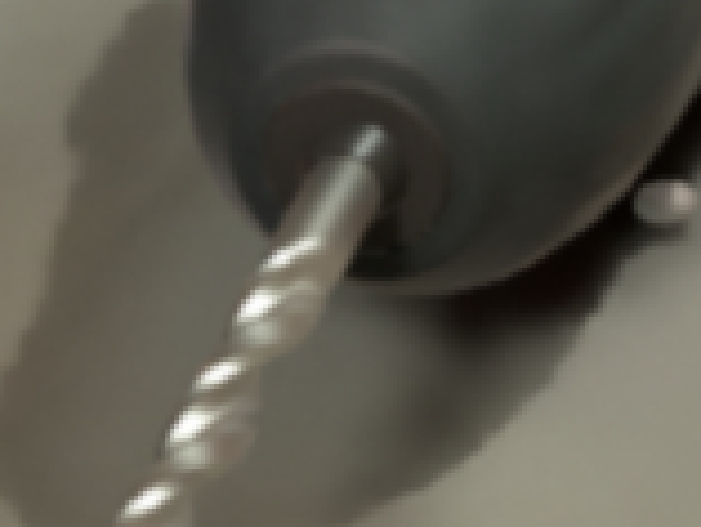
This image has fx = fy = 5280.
Relative to the camera, the spot at pixel (203, 390) sits at a depth of 35 cm.
In this image, the depth of the spot at pixel (622, 15) is roughly 38 cm.
Looking through the camera, the spot at pixel (529, 216) is about 38 cm away.
Along the camera's viewing axis, the spot at pixel (162, 475) is 34 cm out.
The z-distance from the camera to the spot at pixel (252, 328) is 35 cm.
The scene depth at the spot at pixel (234, 328) is 36 cm.
The camera sees the spot at pixel (622, 42) at a depth of 38 cm.
Measured in 3D, the distance from the spot at pixel (203, 390) to the spot at pixel (622, 42) is 5 cm.
